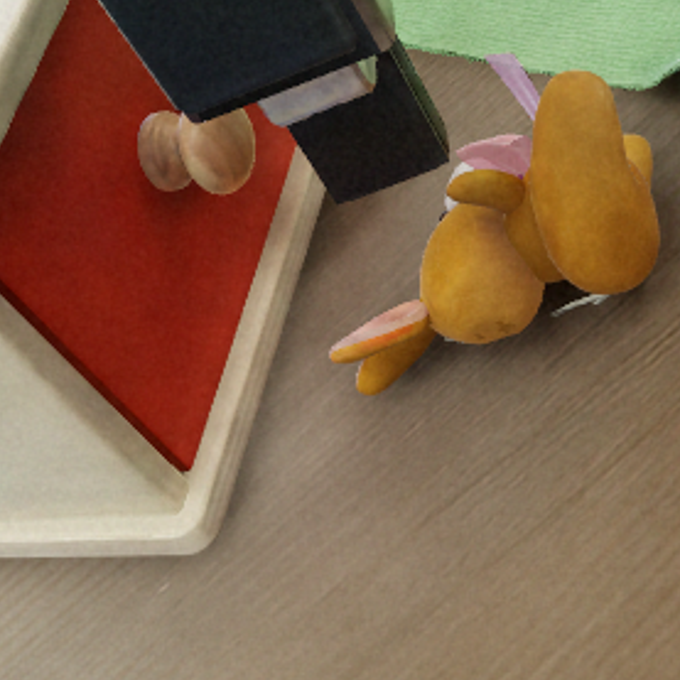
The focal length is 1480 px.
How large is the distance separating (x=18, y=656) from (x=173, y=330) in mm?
83

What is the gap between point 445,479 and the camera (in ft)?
1.043

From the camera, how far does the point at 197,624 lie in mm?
326

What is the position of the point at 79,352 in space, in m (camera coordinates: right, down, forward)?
(-0.054, 0.003, 0.309)

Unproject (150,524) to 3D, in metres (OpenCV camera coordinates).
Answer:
(-0.043, 0.042, 0.336)

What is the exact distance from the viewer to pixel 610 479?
0.298 metres

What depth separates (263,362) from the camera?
1.179ft

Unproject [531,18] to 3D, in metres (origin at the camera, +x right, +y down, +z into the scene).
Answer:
(0.052, -0.087, 0.396)

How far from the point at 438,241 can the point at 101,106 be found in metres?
0.079

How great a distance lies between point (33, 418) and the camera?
31.1cm

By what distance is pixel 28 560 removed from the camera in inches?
14.25

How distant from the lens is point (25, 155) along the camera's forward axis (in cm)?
30.0

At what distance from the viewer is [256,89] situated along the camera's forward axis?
0.200 metres

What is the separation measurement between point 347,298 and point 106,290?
7.0cm

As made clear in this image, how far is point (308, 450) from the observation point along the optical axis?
1.120ft
